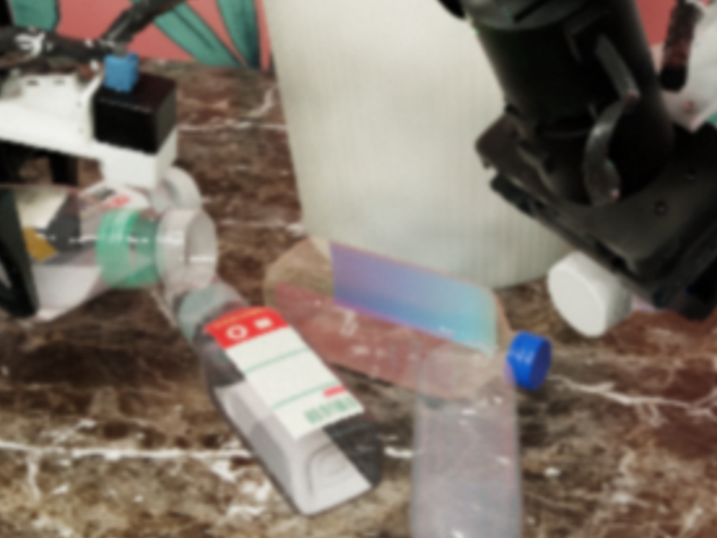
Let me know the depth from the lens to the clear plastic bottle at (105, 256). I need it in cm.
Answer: 63.0 cm
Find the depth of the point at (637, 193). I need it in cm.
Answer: 48.8 cm
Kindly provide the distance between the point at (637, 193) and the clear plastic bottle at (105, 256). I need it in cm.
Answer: 27.6 cm
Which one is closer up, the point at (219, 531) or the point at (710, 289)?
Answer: The point at (710, 289)
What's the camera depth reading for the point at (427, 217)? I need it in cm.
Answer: 78.7 cm
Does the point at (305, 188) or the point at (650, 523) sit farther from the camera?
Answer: The point at (305, 188)
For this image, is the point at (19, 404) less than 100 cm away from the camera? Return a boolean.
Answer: True
